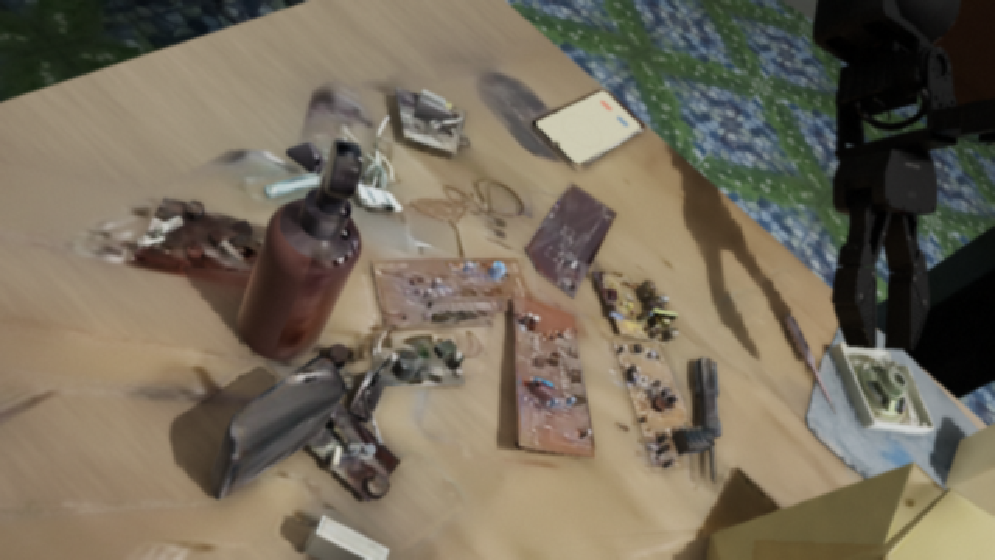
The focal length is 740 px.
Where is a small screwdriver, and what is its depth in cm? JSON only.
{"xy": [795, 333], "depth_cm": 82.2}
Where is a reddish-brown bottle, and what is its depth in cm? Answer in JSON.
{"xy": [293, 280], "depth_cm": 46.9}
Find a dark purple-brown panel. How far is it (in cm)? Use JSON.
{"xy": [562, 227], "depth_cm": 76.4}
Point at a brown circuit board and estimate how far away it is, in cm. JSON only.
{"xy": [478, 291], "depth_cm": 66.6}
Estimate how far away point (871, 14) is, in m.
0.683
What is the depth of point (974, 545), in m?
0.513
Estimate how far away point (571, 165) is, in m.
0.829
